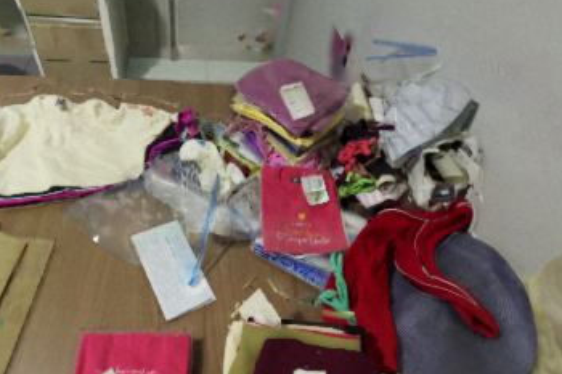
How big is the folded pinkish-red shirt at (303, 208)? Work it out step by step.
True span ≈ 21.3 cm
Edge pixels: (301, 167), (306, 255)
Span in pixels = √((306 − 301)² + (255 − 167)²) = 88 px
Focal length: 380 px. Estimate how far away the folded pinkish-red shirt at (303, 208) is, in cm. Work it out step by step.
Distance from the camera = focal length × true span ÷ span in pixels = 380 × 21.3 ÷ 88 = 92.0 cm
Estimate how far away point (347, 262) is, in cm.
80.3
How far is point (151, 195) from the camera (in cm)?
87.4
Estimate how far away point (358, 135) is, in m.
0.983
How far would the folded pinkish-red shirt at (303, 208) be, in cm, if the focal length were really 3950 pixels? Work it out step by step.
Distance from the camera = focal length × true span ÷ span in pixels = 3950 × 21.3 ÷ 88 = 956.1 cm
